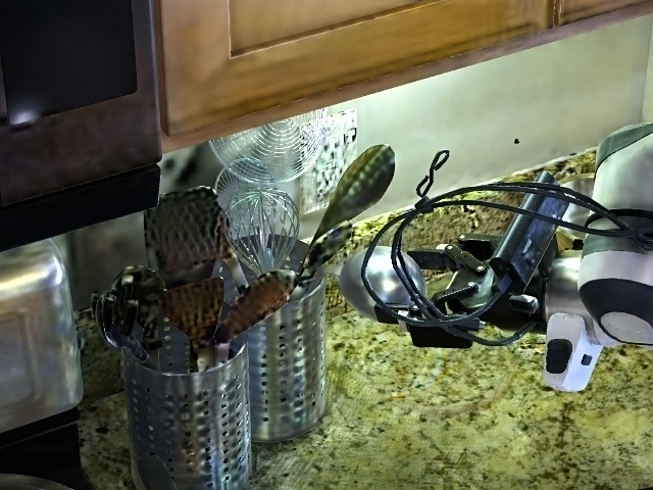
### Please compute the straight-line distance between the dark pasta server near (117, 326) and the wooden spatula near (190, 306). A rough figure will do.
roughly 0.1 m

### The wire utensil near (258, 184) is how far from the camera? A rough figure will do.
The camera is 1.8 m from the wire utensil near (258, 184).

### Camera-to-wooden spoon near (267, 289) range? A rough figure will do.
Around 1.7 m.

